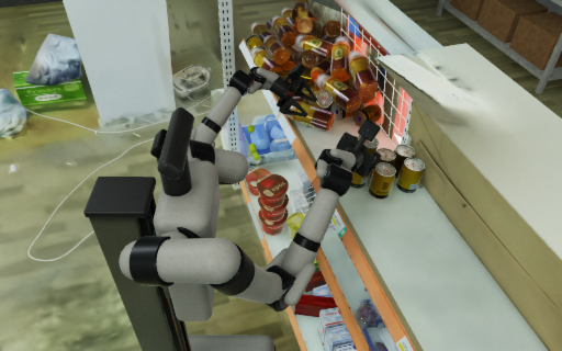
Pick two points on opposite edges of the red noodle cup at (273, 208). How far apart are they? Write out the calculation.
True size ≈ 12.2 cm
Opposite edges: (260, 209), (286, 208)
Apparent size = √((286 − 260)² + (209 − 208)²) = 26 px
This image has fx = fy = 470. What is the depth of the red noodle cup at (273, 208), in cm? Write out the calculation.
Distance from the camera = focal length × true size ÷ apparent size = 470 × 12.2 ÷ 26 = 220.5 cm
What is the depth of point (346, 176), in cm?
106.2
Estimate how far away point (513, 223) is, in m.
1.053
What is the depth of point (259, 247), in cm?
242.3
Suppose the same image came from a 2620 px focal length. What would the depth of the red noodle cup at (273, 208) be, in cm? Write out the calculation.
Distance from the camera = focal length × true size ÷ apparent size = 2620 × 12.2 ÷ 26 = 1229.4 cm
